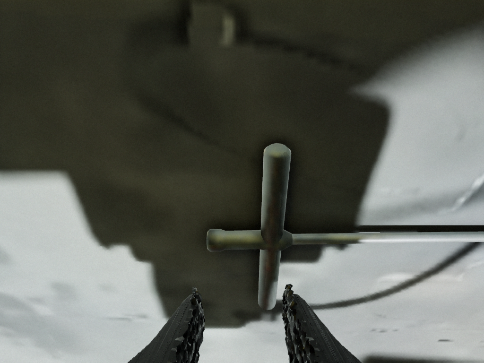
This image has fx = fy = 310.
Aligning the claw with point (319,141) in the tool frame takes 1.0 inches to the right and 2.4 inches up.
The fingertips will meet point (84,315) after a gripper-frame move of 3.4 inches to the left, 1.8 inches down and 1.3 inches forward.
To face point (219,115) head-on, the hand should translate 0.3 inches to the left and 2.8 inches up.
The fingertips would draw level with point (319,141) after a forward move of 0.3 inches.
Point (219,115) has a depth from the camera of 3.7 inches.
